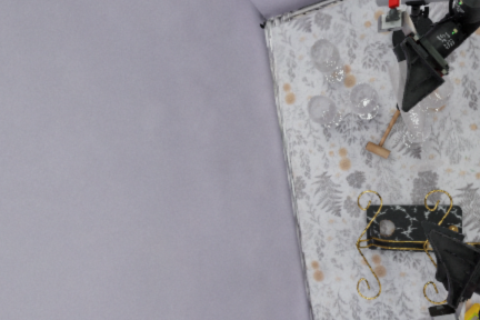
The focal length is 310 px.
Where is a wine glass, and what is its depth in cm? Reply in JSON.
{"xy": [336, 70], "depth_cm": 99.6}
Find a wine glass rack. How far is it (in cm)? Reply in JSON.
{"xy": [411, 217], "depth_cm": 94.2}
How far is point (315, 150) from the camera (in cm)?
105.1
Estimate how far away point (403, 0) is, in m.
0.726
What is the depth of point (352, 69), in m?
0.992
